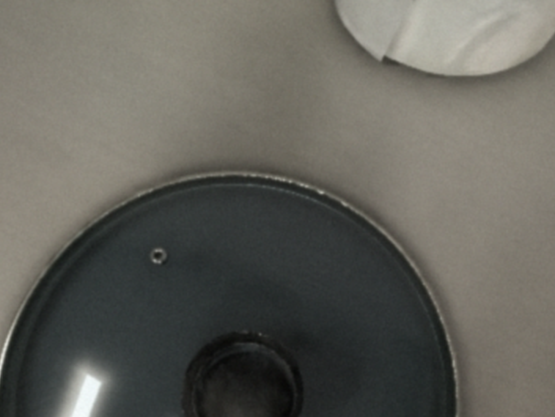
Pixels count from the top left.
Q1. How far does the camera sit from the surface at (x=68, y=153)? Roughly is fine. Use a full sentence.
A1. The camera is separated from the surface at (x=68, y=153) by 12 inches.

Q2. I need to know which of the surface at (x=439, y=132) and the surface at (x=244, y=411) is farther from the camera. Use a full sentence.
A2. Measured from the camera, the farther of the surface at (x=439, y=132) and the surface at (x=244, y=411) is the surface at (x=439, y=132).

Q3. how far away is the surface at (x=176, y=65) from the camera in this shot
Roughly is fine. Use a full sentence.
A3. The range from the camera to the surface at (x=176, y=65) is 13 inches.

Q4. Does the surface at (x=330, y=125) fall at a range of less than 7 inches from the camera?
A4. no

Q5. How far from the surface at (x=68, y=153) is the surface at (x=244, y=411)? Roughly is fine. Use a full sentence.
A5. The 3D distance between the surface at (x=244, y=411) and the surface at (x=68, y=153) comes to 7 inches.

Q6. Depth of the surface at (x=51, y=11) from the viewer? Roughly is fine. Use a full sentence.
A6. In camera coordinates, the surface at (x=51, y=11) has a depth of 13 inches.

